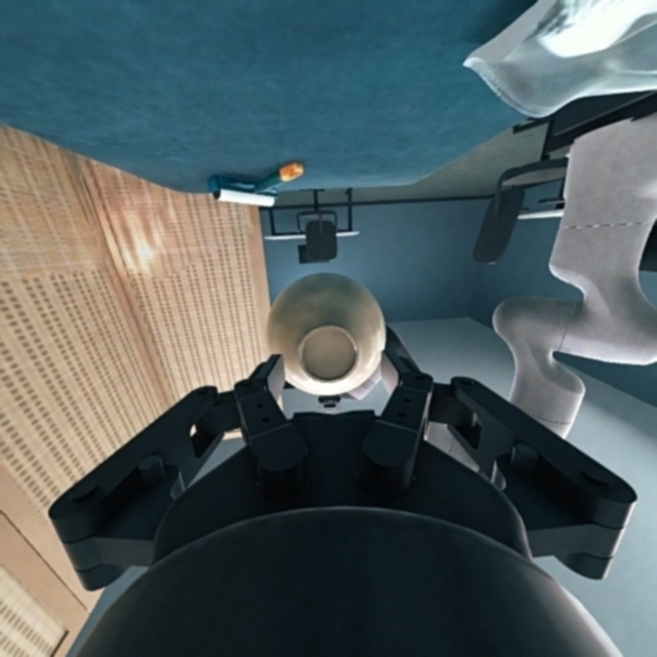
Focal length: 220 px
The distance between the camera and the lint roller seen at x=237, y=188 comes out to 53.0 cm.
The estimated depth of the beige bowl seen at x=307, y=321 from the camera is 17.0 cm.
The spot at x=590, y=129 lies at roughly 36.1 cm from the camera.
The distance from the camera to the spot at x=566, y=54 is 15.7 cm.
The photo places the spot at x=265, y=374 at a depth of 11.9 cm.
